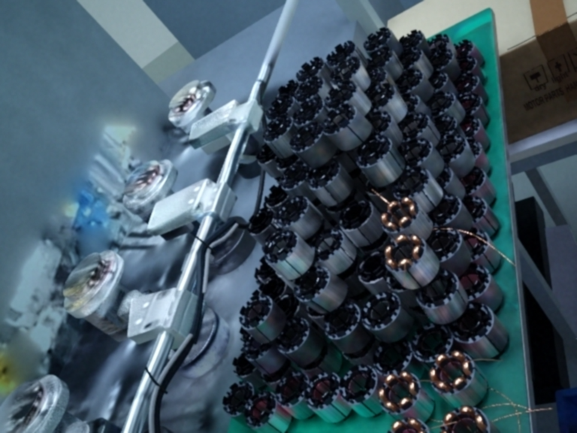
Question: Which sits further from the lens, the spot at pixel (463, 46) or the copper wound stator seen at (413, 218)?
Answer: the spot at pixel (463, 46)

Question: State how much farther from the camera the spot at pixel (575, 319) is than the spot at pixel (81, 324).
Answer: 349mm

Question: Need to know if the spot at pixel (435, 348) is further from the camera than the spot at pixel (243, 101). Yes or no?
Answer: no

Question: What's the depth of the spot at pixel (196, 162) in this frame?
Answer: 1178mm

Question: Quick check: how far is the copper wound stator seen at (413, 218) from the spot at pixel (81, 324)?
Answer: 694mm

